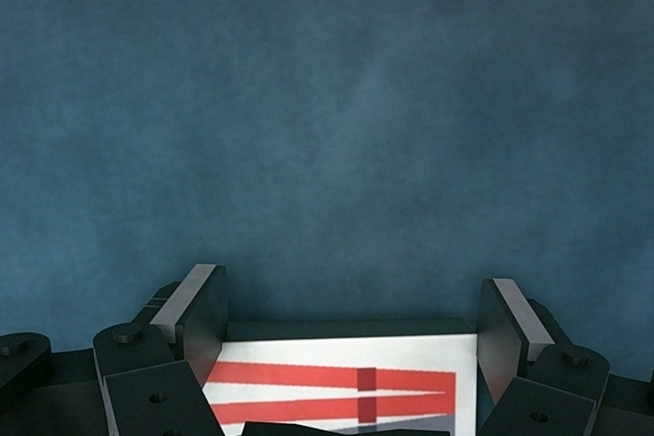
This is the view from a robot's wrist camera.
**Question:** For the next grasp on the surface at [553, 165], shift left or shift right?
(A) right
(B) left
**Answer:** (A)

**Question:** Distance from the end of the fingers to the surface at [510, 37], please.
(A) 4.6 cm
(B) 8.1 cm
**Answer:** (B)

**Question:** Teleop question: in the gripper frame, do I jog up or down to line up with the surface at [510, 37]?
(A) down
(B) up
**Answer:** (B)

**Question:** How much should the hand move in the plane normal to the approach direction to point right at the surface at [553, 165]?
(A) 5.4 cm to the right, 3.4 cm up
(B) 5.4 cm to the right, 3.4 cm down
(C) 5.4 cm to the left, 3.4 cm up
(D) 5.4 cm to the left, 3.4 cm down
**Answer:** (A)

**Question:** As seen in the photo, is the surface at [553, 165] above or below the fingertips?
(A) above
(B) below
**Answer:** (A)

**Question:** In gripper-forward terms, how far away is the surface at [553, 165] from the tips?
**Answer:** 1.9 cm

